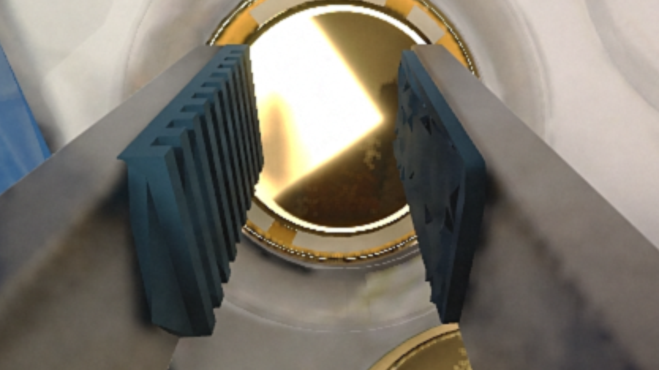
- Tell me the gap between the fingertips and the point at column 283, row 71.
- 2.4 cm in a straight line.
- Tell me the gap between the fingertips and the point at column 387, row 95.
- 2.4 cm in a straight line.
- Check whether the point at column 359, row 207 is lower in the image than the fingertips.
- Yes.
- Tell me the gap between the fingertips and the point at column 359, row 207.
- 3.1 cm in a straight line.
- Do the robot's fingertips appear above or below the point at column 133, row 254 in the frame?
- The robot's fingertips appear above the point at column 133, row 254 in the frame.
